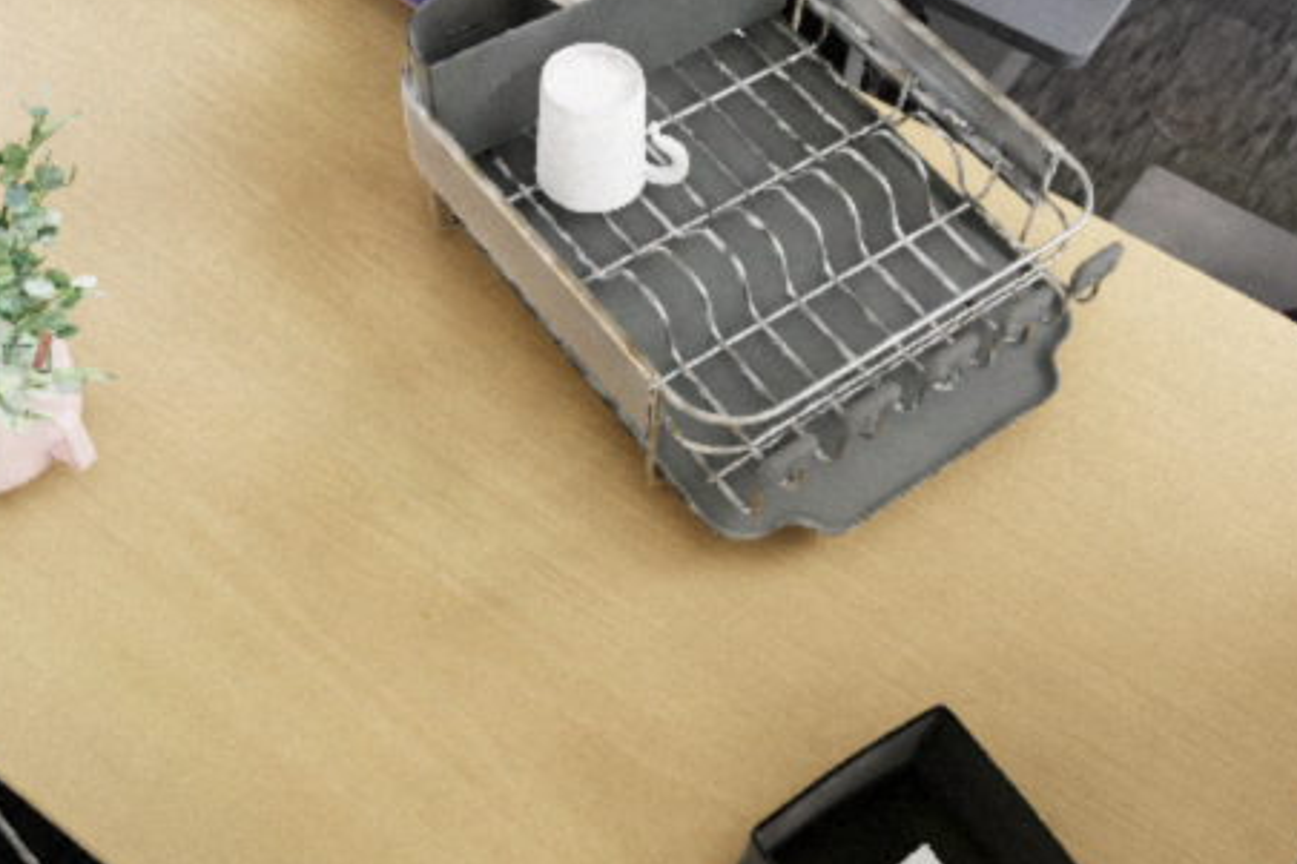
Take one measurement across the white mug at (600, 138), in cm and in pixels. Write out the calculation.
True size ≈ 10.5 cm
Edge pixels: (563, 48), (627, 203)
Size in pixels = sqrt((627 - 563)^2 + (203 - 48)^2) = 168 px
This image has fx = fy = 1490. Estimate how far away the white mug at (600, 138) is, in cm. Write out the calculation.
Depth = focal length * true size / size in pixels = 1490 * 10.5 / 168 = 93.1 cm
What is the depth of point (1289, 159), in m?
2.184
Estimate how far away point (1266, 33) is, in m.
2.331
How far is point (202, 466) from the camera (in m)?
0.906
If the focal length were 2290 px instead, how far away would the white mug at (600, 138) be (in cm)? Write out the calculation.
Depth = focal length * true size / size in pixels = 2290 * 10.5 / 168 = 143.1 cm
